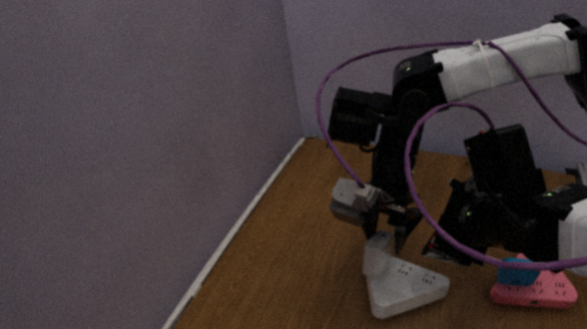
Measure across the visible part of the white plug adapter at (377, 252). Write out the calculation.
Physical size ≈ 7.5 cm
Edge pixels: (374, 278), (380, 230)
Apparent size = √((380 - 374)² + (278 - 230)²) = 48 px
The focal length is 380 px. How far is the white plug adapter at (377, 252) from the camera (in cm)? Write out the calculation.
Depth = focal length · physical size / apparent size = 380 · 7.5 / 48 = 59.4 cm
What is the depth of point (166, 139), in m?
0.557
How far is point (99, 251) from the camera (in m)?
0.462
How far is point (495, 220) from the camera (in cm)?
36.7
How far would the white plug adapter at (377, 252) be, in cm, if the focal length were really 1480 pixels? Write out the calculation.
Depth = focal length · physical size / apparent size = 1480 · 7.5 / 48 = 231.2 cm
